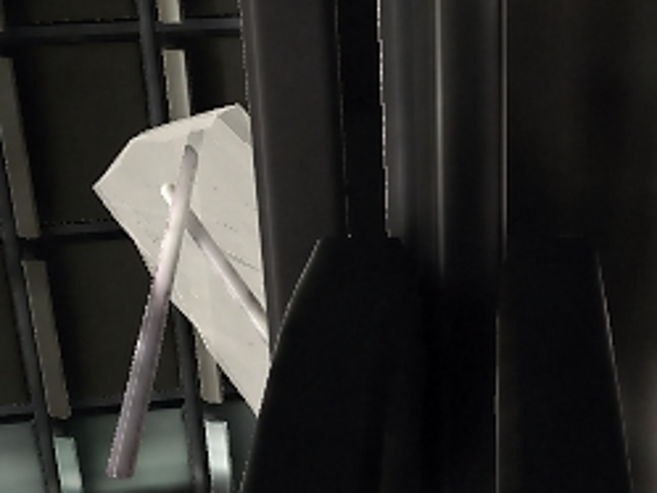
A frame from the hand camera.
Of the surface at column 481, row 32 and the surface at column 62, row 230, the one farther from the camera is the surface at column 62, row 230.
The depth of the surface at column 106, row 238 is 35.4 cm.
In camera coordinates, the surface at column 341, row 267 has a depth of 8.0 cm.
